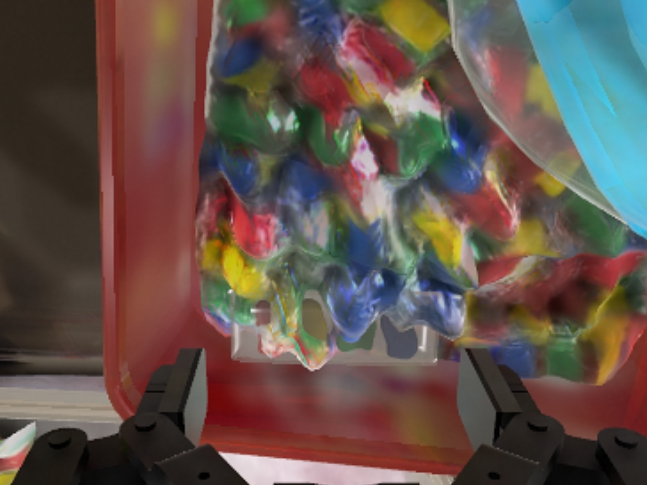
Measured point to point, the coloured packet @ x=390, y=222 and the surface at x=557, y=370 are 8.5 centimetres apart.
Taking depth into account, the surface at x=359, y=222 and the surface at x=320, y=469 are 11.2 centimetres apart.
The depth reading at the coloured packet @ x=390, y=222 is 23.0 centimetres.
